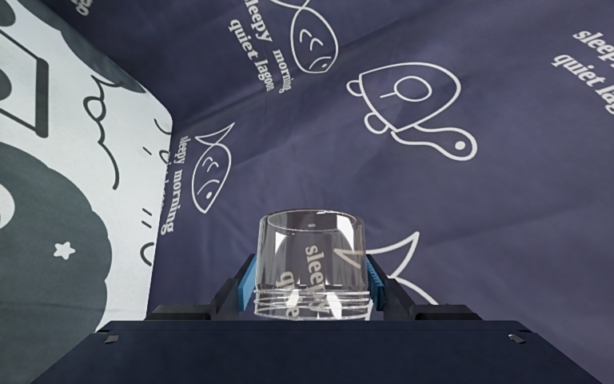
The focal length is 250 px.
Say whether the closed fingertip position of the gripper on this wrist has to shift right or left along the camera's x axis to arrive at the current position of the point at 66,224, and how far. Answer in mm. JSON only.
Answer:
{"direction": "left", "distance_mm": 360}

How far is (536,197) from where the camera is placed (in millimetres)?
301

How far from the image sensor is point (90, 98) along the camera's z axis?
480mm

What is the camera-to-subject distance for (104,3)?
1.615 ft

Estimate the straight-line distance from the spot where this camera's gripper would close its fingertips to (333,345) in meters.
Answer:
0.113

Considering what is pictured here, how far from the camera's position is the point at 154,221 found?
0.524 metres

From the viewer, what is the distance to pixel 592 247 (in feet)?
0.871

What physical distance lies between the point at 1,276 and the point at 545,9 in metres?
0.858

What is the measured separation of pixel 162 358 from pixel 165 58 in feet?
2.293

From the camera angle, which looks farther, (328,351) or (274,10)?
(274,10)

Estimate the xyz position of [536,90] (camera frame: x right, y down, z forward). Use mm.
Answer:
(312, -137, 342)

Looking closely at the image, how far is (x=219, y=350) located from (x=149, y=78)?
73.9 centimetres

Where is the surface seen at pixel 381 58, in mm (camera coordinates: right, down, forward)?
(147, -262, 495)

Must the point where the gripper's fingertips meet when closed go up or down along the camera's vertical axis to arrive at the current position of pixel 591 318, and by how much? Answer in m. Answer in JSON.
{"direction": "down", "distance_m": 0.063}

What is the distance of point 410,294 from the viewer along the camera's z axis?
1.005 feet

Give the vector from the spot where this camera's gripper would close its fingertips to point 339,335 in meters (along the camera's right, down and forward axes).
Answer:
(0.009, -0.006, -0.108)

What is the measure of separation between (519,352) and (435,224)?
26.7 centimetres

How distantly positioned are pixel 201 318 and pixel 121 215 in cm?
46.3

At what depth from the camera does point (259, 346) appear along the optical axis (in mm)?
83

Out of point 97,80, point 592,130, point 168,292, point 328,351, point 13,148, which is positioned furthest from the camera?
point 97,80

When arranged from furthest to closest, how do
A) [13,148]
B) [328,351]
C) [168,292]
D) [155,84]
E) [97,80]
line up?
[155,84]
[97,80]
[168,292]
[13,148]
[328,351]

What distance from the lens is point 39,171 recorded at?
365 mm

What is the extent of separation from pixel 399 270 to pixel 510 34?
42.4 cm

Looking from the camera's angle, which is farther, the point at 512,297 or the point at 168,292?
the point at 168,292

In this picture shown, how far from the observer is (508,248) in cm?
29.3

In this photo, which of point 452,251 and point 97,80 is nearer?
point 452,251

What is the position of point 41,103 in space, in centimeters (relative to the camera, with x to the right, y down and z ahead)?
(-41.9, -13.9, 39.7)
